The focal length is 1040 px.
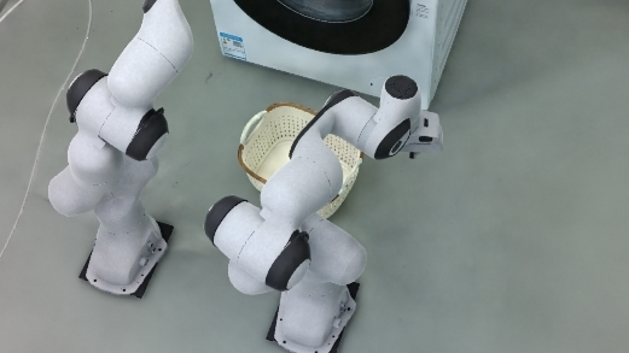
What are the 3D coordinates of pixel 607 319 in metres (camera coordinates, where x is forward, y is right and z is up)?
(2.499, 0.705, -0.344)

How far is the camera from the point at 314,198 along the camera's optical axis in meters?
1.925

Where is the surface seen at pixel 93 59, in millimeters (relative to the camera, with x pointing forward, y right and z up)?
(2925, -625, 332)

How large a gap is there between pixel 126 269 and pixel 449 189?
0.842m

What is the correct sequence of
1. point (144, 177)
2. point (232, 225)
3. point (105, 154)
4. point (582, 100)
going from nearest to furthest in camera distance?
1. point (232, 225)
2. point (105, 154)
3. point (144, 177)
4. point (582, 100)

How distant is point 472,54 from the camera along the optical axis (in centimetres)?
287.4

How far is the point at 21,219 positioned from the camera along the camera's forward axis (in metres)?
2.698

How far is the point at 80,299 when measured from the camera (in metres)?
2.587

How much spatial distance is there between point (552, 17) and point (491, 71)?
0.853 ft

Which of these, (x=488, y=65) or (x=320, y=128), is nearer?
(x=320, y=128)

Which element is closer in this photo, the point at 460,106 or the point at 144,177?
the point at 144,177

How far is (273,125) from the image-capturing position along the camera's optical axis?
8.868 ft

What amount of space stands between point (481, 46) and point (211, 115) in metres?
0.776

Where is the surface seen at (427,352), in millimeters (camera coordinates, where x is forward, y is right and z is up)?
(2483, 270, -418)

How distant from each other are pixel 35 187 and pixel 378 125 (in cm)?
106.6

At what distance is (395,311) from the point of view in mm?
2534

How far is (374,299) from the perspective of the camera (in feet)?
8.370

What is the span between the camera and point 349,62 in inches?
105.37

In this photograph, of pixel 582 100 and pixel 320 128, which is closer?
pixel 320 128

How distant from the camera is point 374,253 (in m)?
2.608

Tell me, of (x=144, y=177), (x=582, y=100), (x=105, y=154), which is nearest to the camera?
(x=105, y=154)

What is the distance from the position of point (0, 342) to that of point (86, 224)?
35.6 centimetres

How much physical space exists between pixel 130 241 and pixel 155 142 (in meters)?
0.563
